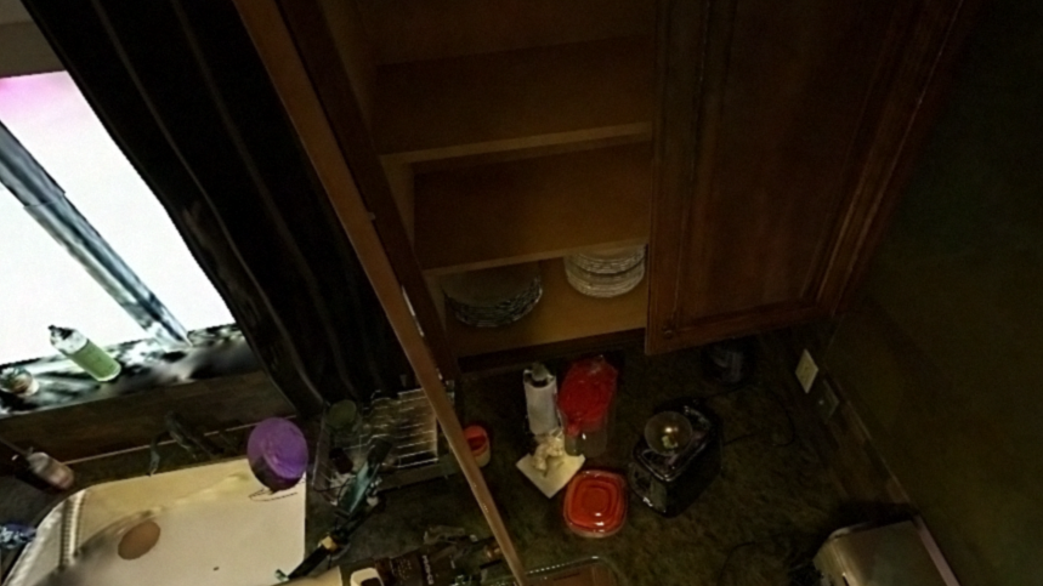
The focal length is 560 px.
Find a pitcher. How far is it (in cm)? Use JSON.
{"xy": [593, 447], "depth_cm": 155.9}
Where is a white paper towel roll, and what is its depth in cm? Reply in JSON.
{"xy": [545, 419], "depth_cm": 158.9}
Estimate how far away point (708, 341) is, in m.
1.255
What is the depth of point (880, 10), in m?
0.769
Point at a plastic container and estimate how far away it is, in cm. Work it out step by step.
Pixel: (605, 510)
Opposite edges: (564, 499), (626, 503)
Size in pixels = √((626 - 564)² + (503 - 499)²) = 62 px
Physical size ≈ 16.0 cm
Distance = focal length · physical size / size in pixels = 560 · 16.0 / 62 = 144.5 cm
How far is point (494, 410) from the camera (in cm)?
174.2
